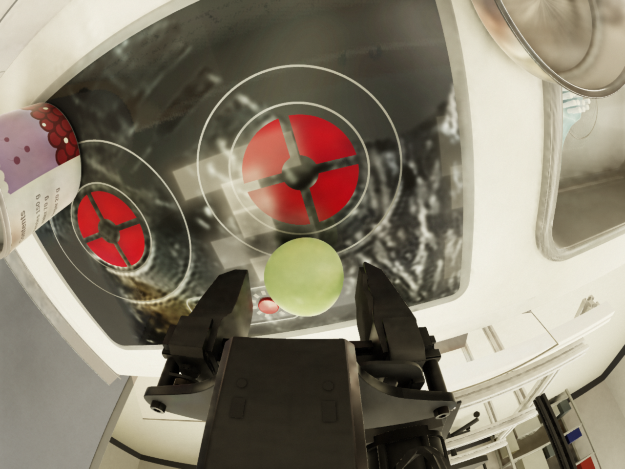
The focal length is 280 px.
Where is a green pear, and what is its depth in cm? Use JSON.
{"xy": [304, 274], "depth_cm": 10.9}
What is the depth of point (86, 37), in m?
0.082
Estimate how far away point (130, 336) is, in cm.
18.1
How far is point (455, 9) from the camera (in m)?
0.083
